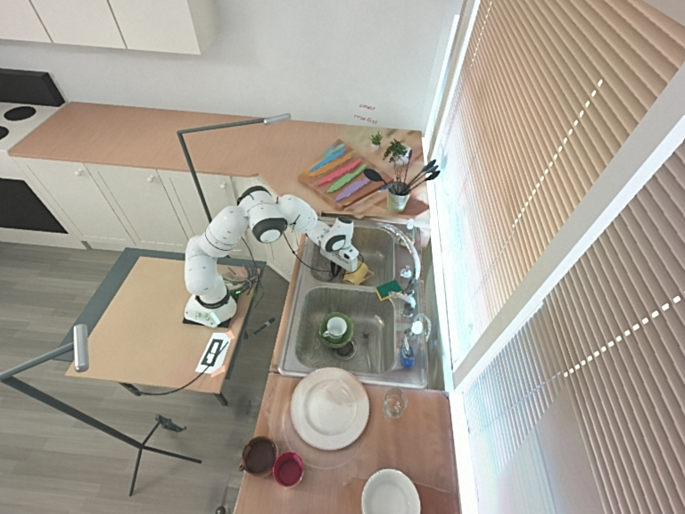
true distance the wooden board at 338,147 to the large white plate at 332,403: 5 feet
farther from camera (the wooden board at 338,147 vs the clear drinking glass at 397,410): the wooden board
camera-to-surface at 83,220 distance: 8 feet
